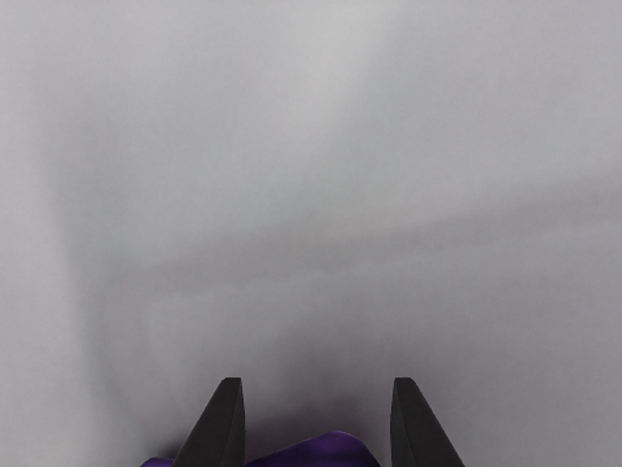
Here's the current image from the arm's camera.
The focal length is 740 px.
### How far away does the surface at <283, 462> sit from the point where this was shot? Round it. Tell me briefly.
The surface at <283, 462> is at a depth of 11 cm.

### How far away does the surface at <316, 439> sit from the point where this was shot? Round it. Tell me briefly.
The surface at <316, 439> is at a depth of 10 cm.

### How far away does the surface at <340, 435> sit from the point where this was shot? Round it. Tell me briefly.
The surface at <340, 435> is at a depth of 10 cm.

### How far away does the surface at <391, 422> sit from the point where this was shot? Round it. Tell me briefly.
The surface at <391, 422> is at a depth of 13 cm.

### How far away does the surface at <340, 444> sit from the point where this was shot? Round it. Tell me briefly.
The surface at <340, 444> is at a depth of 10 cm.

### How far away does the surface at <417, 445> sit from the point where this was shot? Round it. Tell me briefly.
The surface at <417, 445> is at a depth of 11 cm.

### Say the depth of the surface at <424, 448>. Round it. Tell me briefly.
The z-distance from the camera to the surface at <424, 448> is 11 cm.

